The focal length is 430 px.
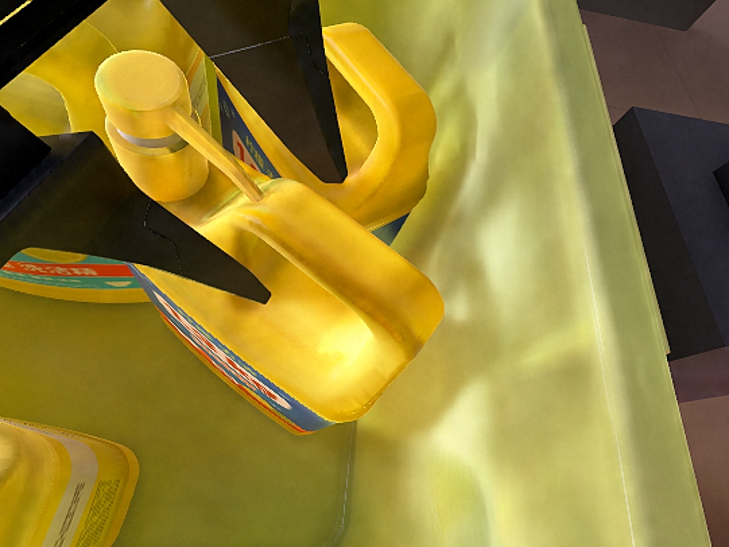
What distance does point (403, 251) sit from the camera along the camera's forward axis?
27.8 centimetres

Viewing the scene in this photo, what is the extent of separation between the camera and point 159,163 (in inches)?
5.97

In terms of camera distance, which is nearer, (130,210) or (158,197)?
(130,210)

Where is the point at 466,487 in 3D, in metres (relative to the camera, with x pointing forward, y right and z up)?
(0.146, 0.035, -0.072)

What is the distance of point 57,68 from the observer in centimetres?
15.2

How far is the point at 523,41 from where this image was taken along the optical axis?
16.2 centimetres

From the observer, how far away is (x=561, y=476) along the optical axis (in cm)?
10.5

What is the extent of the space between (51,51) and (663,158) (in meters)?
0.283

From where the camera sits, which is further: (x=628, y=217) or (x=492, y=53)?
(x=492, y=53)

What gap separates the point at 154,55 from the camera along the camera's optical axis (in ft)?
0.461

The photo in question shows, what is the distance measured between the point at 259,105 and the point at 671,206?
205 mm

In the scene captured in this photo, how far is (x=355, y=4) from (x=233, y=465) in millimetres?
319

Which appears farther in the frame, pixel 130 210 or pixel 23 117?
pixel 23 117

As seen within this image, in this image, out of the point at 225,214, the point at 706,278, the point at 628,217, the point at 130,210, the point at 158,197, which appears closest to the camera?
the point at 130,210

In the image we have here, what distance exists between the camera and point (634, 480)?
87mm

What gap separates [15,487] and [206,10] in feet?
0.514

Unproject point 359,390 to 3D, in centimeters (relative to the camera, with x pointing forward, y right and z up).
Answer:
(15.9, -0.2, -4.3)

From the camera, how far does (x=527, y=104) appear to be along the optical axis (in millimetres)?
152

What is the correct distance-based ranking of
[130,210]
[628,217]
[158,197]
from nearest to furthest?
1. [130,210]
2. [628,217]
3. [158,197]

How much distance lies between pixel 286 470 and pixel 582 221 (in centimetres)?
27.9

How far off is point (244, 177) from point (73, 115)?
0.299 ft

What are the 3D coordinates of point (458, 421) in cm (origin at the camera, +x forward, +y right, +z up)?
(16.0, 3.5, -5.5)

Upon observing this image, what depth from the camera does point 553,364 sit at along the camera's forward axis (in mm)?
115
